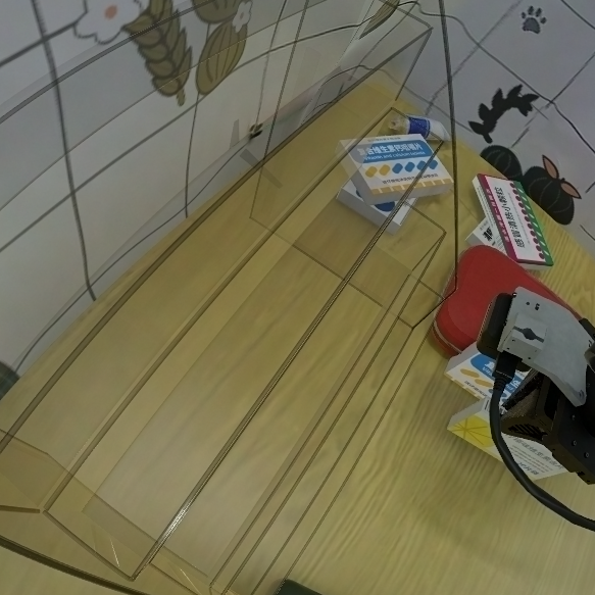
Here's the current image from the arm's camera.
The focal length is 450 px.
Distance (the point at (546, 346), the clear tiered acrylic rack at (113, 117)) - 10 inches
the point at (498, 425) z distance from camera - 9 inches
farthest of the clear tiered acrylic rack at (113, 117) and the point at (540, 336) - the point at (540, 336)
